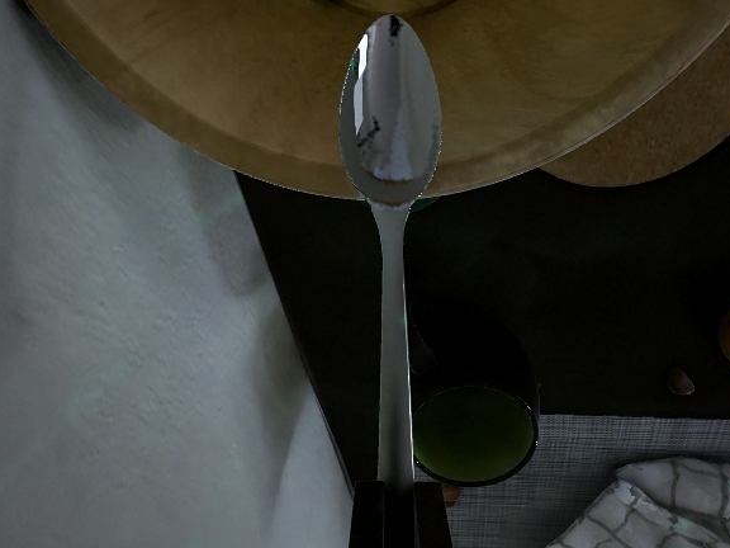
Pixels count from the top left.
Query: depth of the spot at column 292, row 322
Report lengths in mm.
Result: 426 mm
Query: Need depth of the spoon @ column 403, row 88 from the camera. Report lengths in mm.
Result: 152 mm
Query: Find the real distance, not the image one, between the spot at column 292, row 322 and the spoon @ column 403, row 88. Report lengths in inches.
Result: 11.9 in
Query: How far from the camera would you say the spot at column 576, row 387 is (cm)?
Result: 42.2 cm
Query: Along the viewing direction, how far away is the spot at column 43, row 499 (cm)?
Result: 17.5 cm
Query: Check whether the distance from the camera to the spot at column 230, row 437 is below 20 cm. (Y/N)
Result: N
